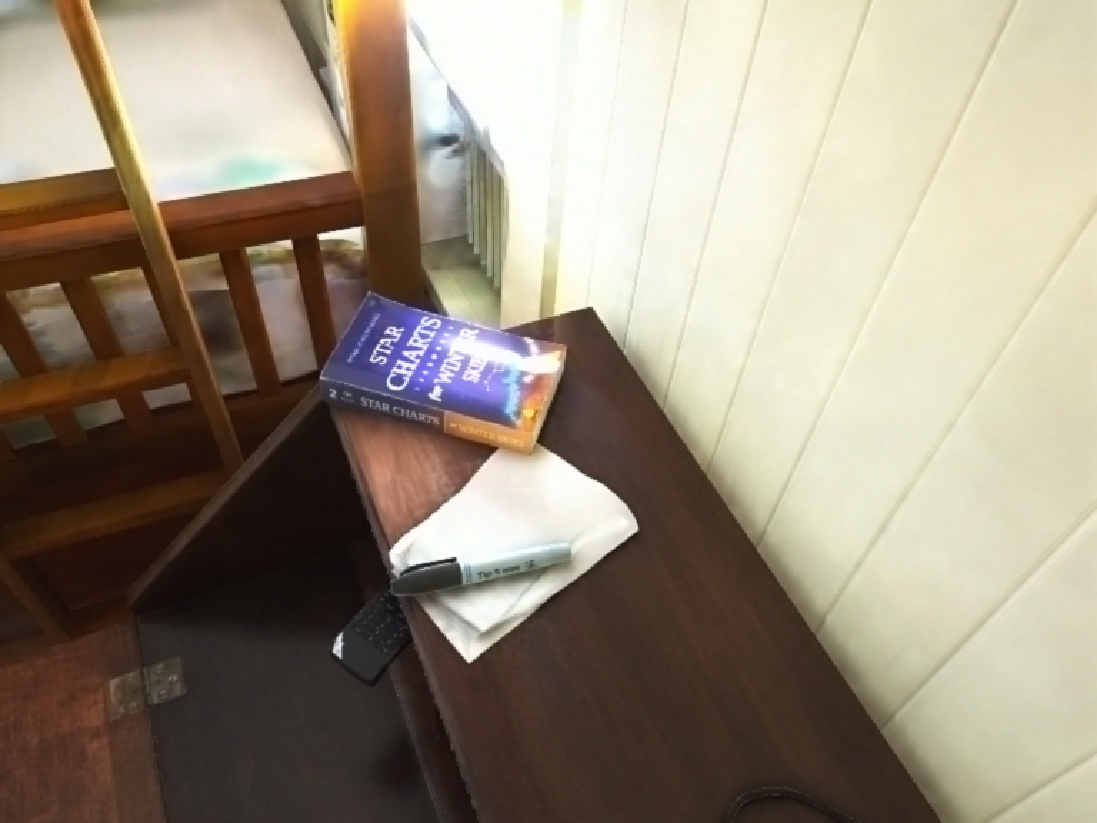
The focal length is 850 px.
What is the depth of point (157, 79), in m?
1.50
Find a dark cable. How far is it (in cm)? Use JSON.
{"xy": [764, 790], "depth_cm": 54.5}
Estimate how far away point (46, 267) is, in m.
1.08
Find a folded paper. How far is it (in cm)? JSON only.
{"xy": [473, 526], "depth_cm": 66.6}
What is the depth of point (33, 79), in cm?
147.9
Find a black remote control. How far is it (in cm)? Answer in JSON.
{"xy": [370, 627], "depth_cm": 70.8}
